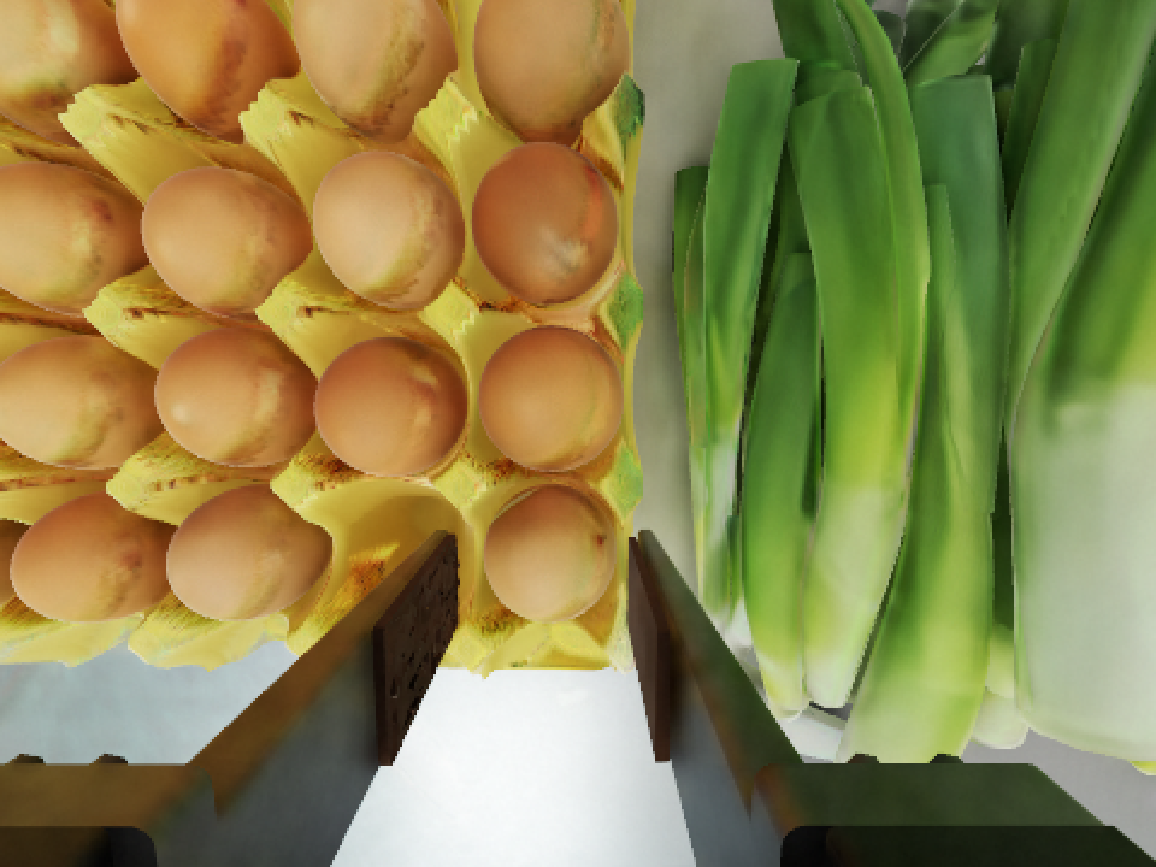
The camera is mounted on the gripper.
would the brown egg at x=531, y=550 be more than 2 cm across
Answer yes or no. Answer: Yes.
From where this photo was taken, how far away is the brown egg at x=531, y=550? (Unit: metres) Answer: 0.134 m.
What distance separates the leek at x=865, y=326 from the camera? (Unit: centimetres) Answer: 13.8 cm.
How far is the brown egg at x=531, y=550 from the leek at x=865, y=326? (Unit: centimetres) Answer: 11.7 cm.
